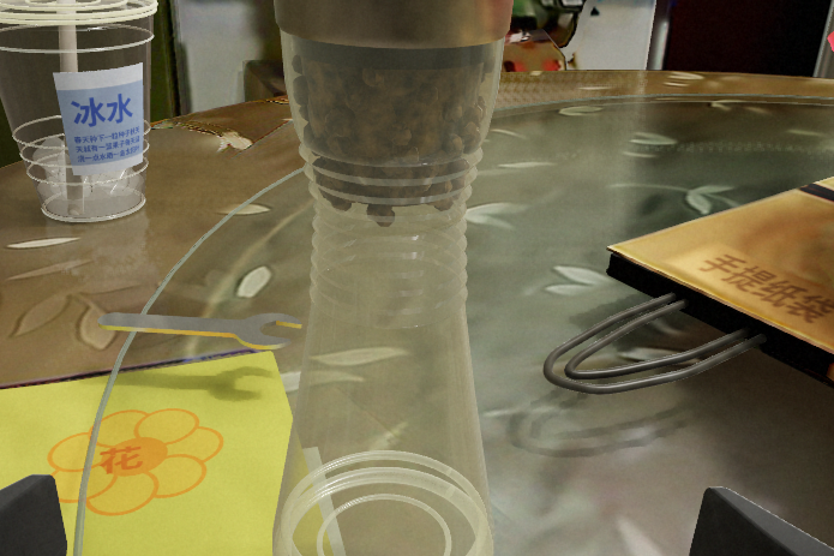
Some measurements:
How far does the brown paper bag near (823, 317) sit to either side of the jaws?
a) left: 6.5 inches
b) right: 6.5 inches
b
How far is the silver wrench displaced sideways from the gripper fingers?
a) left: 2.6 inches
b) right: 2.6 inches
a
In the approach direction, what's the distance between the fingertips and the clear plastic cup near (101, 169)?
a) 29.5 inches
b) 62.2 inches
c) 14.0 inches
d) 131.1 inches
c
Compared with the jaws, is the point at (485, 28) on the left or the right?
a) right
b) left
a
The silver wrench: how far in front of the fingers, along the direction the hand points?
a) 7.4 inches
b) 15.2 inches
a
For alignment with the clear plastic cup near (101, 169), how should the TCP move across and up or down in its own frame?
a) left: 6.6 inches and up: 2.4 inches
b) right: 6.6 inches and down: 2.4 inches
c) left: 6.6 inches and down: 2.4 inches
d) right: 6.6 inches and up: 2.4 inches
c
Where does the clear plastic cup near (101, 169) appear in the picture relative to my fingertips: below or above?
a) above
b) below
a
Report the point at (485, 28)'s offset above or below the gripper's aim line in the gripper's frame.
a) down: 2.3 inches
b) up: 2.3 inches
b
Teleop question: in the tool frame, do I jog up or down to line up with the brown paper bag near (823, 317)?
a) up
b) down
b
